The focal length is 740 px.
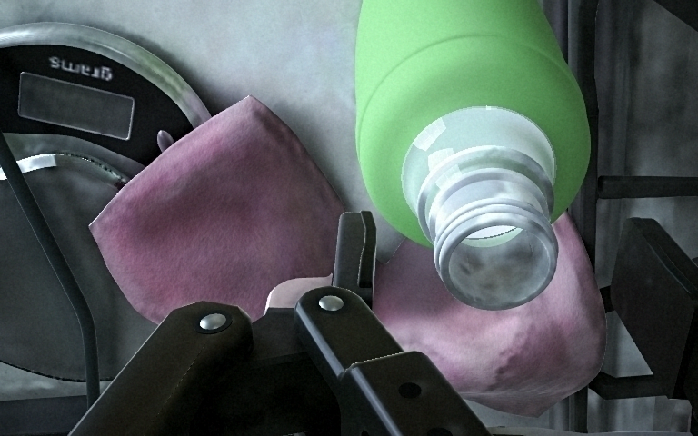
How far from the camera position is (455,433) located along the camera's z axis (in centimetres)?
8.6

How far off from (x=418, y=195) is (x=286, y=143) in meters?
0.181

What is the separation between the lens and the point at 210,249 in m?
0.343

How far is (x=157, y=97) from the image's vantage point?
0.343 meters

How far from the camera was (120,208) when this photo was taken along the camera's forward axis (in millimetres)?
335

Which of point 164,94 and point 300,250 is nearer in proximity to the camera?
point 164,94

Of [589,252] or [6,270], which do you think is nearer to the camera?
[589,252]

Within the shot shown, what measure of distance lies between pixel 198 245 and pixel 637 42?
0.237 meters

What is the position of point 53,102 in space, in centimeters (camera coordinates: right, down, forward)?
(-13.8, -5.4, 34.4)

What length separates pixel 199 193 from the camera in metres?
0.341

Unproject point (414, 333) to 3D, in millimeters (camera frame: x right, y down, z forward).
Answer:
(32, 57, 363)

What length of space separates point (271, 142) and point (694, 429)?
0.253m

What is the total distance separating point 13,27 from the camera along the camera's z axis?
1.106 ft

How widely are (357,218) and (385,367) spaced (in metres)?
0.062

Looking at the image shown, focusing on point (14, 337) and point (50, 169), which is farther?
point (14, 337)

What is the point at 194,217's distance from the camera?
0.343m

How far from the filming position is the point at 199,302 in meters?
0.120
